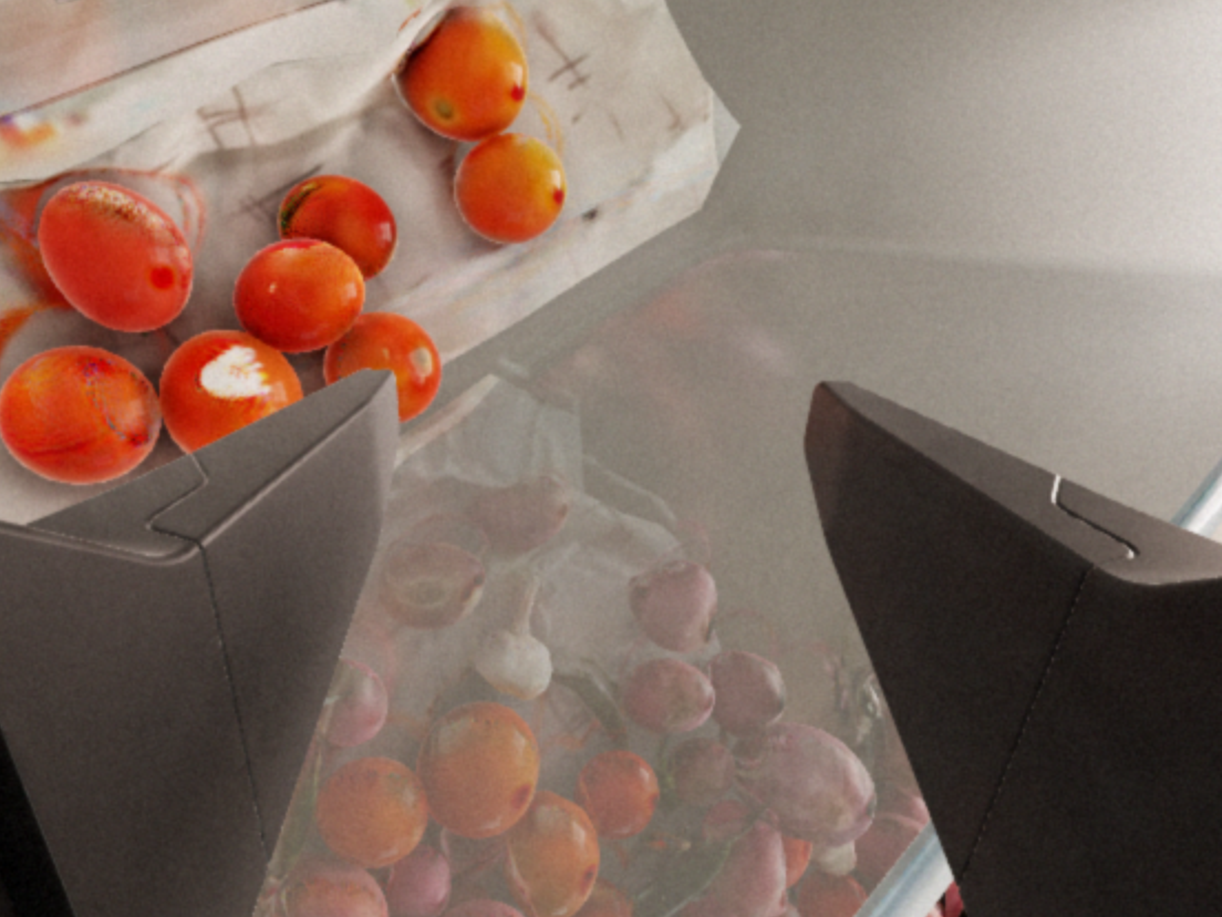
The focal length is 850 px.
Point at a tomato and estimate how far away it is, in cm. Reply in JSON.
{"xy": [116, 421], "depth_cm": 27.8}
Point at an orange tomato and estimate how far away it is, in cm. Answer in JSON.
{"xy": [468, 85], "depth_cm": 33.8}
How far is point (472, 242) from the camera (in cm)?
38.5
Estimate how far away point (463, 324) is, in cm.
38.2
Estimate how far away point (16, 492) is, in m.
0.295
